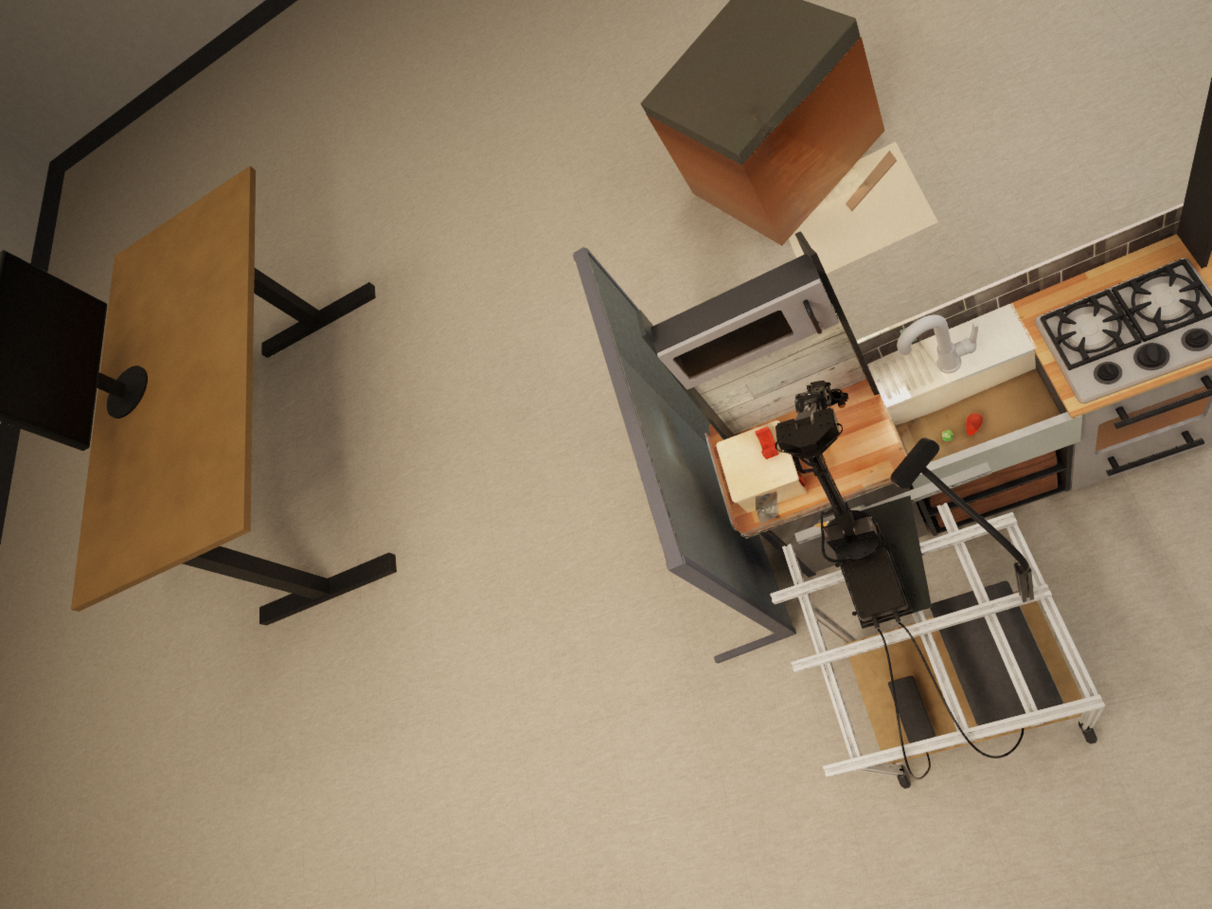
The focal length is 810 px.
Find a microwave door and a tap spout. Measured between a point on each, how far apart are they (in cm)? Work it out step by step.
Microwave door: at (709, 346), depth: about 151.8 cm
Tap spout: at (939, 320), depth: about 158.3 cm
Gap across the image: about 46.1 cm
Depth gap = 158.3 - 151.8 = 6.5 cm
Distance = sqrt(gap across the image^2 + depth gap^2) = sqrt(46.1^2 + 6.5^2) = 46.6 cm
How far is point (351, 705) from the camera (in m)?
2.845
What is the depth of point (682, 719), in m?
2.292
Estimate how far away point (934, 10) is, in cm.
275.0
